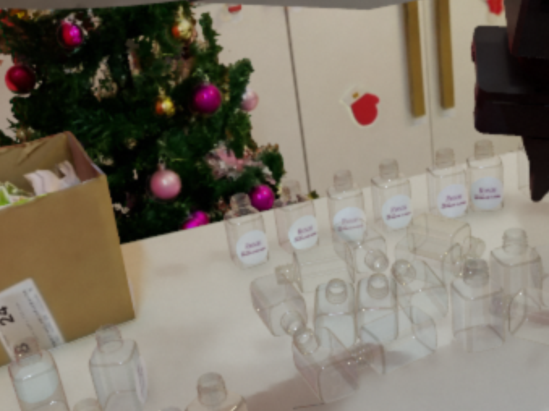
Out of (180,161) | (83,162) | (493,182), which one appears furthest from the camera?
(180,161)

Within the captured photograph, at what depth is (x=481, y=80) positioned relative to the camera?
1.530ft

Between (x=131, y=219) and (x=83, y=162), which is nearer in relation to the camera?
(x=83, y=162)

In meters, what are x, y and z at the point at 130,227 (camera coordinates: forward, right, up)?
(0.986, -0.166, -0.025)

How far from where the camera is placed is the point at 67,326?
637mm

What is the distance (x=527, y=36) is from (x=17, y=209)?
0.353 m

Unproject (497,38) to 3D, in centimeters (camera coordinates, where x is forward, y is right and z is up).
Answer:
(49.5, 12.8, 9.6)

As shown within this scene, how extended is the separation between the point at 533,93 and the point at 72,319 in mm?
368

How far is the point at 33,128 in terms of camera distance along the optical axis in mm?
1032

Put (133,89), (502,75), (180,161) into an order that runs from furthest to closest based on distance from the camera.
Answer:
(133,89) → (180,161) → (502,75)

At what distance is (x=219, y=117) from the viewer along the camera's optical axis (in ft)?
3.482

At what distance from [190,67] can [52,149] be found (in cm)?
34.1

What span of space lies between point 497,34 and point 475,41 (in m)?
0.015

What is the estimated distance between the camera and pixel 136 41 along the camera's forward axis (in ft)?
3.865

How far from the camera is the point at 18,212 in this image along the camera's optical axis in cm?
59.2

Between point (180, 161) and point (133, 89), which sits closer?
point (180, 161)

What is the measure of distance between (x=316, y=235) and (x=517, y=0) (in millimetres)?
320

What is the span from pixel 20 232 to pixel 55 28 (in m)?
0.420

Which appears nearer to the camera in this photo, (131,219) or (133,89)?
(131,219)

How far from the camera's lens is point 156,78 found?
100.7 cm

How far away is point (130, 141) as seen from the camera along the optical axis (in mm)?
1058

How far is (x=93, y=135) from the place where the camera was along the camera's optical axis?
105.8cm

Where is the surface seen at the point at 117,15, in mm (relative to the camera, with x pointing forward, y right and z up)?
(1009, -185, 224)
